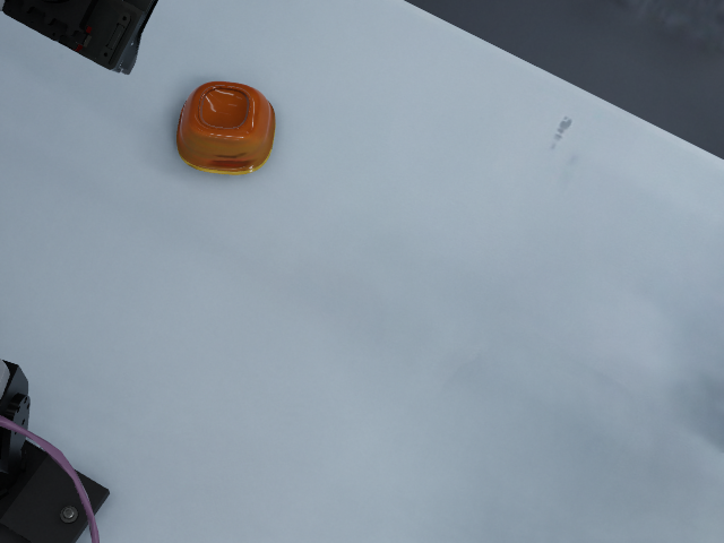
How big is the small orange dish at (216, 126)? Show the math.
True span ≈ 9.6 cm
Opposite edges: (178, 119), (274, 133)
Span in pixels = √((274 − 178)² + (133 − 119)²) = 97 px
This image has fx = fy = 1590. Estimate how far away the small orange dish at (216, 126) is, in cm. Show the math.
Distance = focal length × true span / span in pixels = 1590 × 9.6 / 97 = 157.4 cm
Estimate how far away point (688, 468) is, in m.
1.453
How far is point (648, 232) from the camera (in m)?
1.563
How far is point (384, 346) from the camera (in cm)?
149.7
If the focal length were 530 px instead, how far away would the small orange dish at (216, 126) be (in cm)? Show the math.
Distance = focal length × true span / span in pixels = 530 × 9.6 / 97 = 52.5 cm
